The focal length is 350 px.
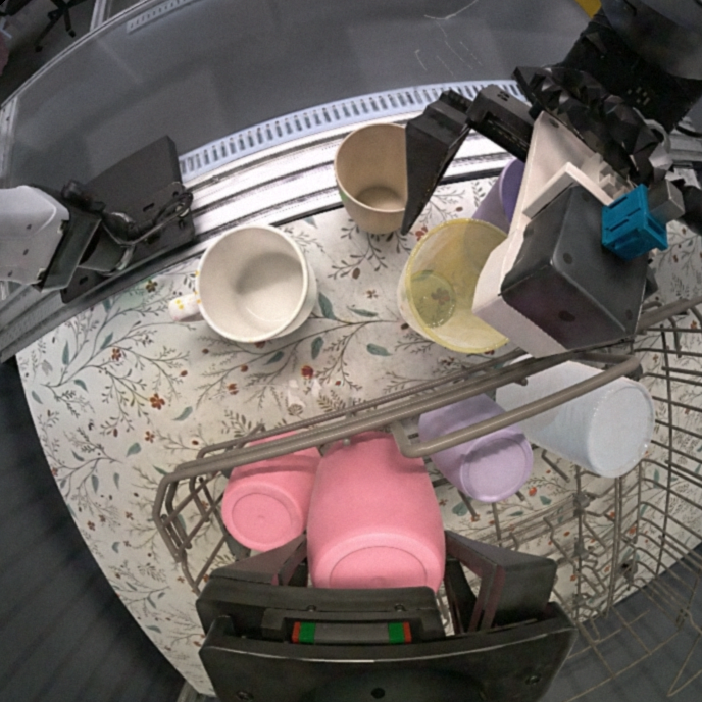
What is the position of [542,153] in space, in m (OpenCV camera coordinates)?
(0.066, -0.069, 0.094)

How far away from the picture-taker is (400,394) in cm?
24.7

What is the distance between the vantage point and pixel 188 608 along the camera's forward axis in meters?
0.37

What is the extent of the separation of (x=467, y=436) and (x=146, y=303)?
357 millimetres

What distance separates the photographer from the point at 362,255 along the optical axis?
33.7cm

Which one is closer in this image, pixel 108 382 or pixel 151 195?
pixel 151 195

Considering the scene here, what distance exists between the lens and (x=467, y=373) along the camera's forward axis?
0.25 metres

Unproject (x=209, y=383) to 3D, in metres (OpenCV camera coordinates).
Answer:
(-0.150, 0.033, 0.348)

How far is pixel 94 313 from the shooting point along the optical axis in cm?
34.2

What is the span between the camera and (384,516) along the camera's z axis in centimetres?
13.1

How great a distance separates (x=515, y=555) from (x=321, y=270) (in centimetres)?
29.7

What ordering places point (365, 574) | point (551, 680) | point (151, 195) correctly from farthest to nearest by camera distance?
1. point (151, 195)
2. point (365, 574)
3. point (551, 680)

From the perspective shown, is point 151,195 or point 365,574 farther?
point 151,195

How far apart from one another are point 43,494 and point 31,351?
226 millimetres

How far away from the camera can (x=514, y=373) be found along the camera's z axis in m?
0.19

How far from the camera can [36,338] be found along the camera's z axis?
34.7 centimetres

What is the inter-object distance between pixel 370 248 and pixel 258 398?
190mm
